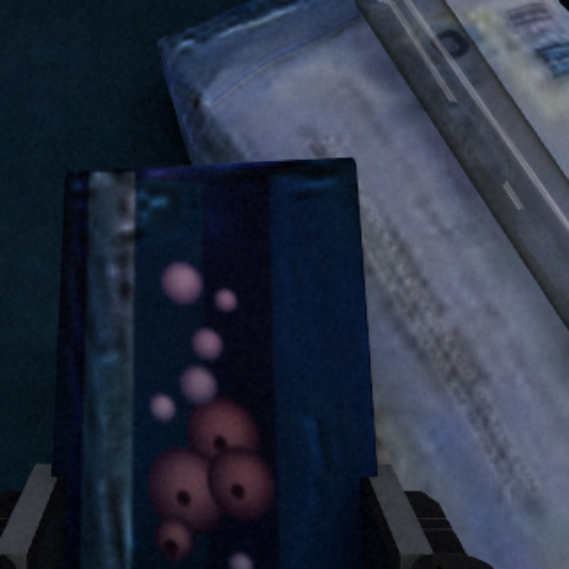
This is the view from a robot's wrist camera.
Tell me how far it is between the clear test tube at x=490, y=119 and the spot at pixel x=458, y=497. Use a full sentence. Between the clear test tube at x=490, y=119 and the spot at pixel x=458, y=497, the distance is 9.2 centimetres.
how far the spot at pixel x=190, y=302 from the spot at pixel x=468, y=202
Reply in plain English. Straight-line distance, the spot at pixel x=190, y=302 to the spot at pixel x=468, y=202: 10.2 centimetres.
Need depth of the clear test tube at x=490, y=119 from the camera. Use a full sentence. Seen from the camera, the clear test tube at x=490, y=119 lies at a depth of 23.6 centimetres.
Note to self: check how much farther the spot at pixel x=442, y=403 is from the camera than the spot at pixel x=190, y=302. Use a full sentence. Subtracting the depth of the spot at pixel x=190, y=302 from that of the spot at pixel x=442, y=403 gives 6.3 centimetres.
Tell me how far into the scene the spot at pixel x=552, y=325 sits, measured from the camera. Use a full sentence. Measured from the camera, the spot at pixel x=552, y=325 is 24.7 centimetres away.
